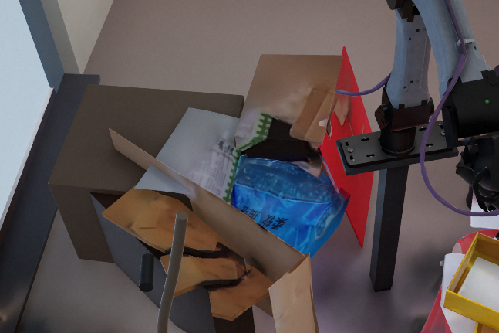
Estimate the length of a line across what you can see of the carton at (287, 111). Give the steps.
Actual size: about 19.6 cm
Edges: (243, 106), (329, 116)
Size in pixels = sqrt((329 - 243)^2 + (116 - 106)^2) = 87 px
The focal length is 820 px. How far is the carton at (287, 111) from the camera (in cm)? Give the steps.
Distance = focal length * actual size / size in pixels = 820 * 19.6 / 87 = 184.7 cm
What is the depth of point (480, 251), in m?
1.314
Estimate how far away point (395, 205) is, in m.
1.649
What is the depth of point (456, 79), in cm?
107.6
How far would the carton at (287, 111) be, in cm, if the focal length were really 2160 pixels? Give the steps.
Distance = focal length * actual size / size in pixels = 2160 * 19.6 / 87 = 486.6 cm
